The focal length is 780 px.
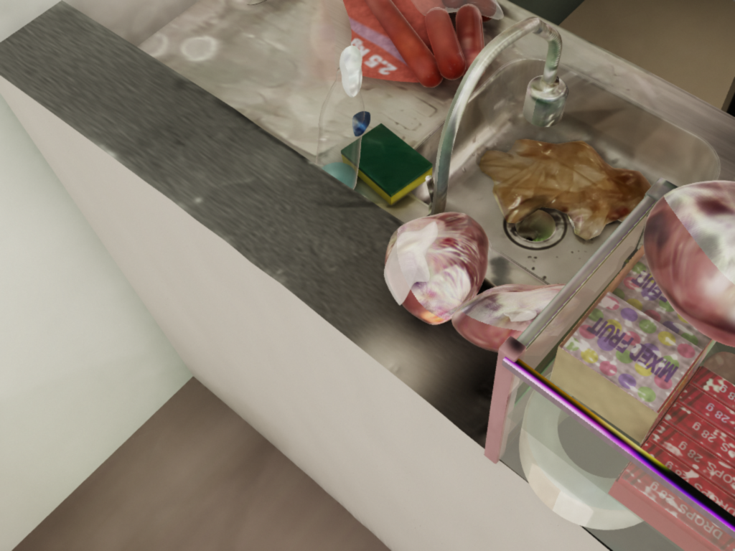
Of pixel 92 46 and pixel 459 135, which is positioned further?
pixel 459 135

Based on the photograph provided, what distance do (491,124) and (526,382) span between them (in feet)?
2.783

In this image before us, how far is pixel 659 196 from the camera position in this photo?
2.032 ft

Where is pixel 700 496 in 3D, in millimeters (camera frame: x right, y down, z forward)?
(215, 143, 501)

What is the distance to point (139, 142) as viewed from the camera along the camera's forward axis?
1035 millimetres

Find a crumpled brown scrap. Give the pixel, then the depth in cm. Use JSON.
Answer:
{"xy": [529, 171], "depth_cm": 127.4}

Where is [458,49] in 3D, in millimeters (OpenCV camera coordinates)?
(142, -355, 1217)

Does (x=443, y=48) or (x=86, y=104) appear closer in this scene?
(x=86, y=104)

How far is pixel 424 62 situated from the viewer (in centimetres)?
122.8

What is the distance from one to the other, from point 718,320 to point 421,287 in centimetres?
33.1

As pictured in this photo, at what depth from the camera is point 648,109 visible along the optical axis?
3.927 feet

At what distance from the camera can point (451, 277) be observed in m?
0.777

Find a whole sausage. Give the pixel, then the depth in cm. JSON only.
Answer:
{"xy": [451, 47], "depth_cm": 121.4}

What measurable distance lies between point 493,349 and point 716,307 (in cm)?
28.8

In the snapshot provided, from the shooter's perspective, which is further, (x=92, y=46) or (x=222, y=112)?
(x=92, y=46)

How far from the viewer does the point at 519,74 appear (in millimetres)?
1301

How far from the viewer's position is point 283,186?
0.970 m

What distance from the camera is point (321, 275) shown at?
89.4 centimetres

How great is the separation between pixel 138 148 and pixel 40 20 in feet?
1.124
